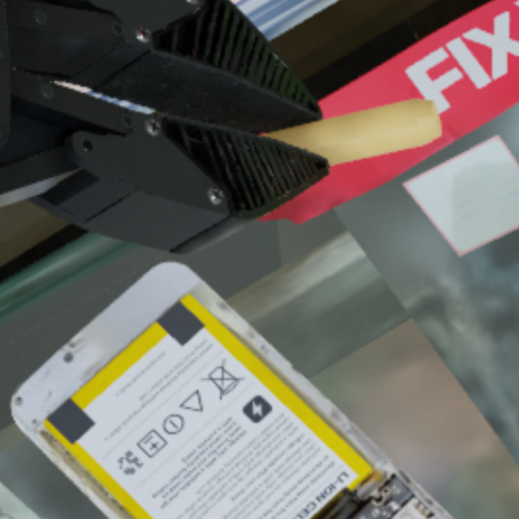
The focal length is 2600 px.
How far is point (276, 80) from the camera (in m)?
0.717
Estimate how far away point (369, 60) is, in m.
1.697
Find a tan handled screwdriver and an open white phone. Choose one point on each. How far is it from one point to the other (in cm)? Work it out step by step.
Tan handled screwdriver: at (408, 132), depth ~ 71.8 cm
Open white phone: at (161, 452), depth ~ 83.8 cm
Gap in the image plane ~ 12.3 cm
Depth gap = 83.8 - 71.8 = 12.0 cm
Straight-line distance = sqrt(gap in the image plane**2 + depth gap**2) = sqrt(12.3**2 + 12.0**2) = 17.2 cm
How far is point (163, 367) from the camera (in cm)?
85.0
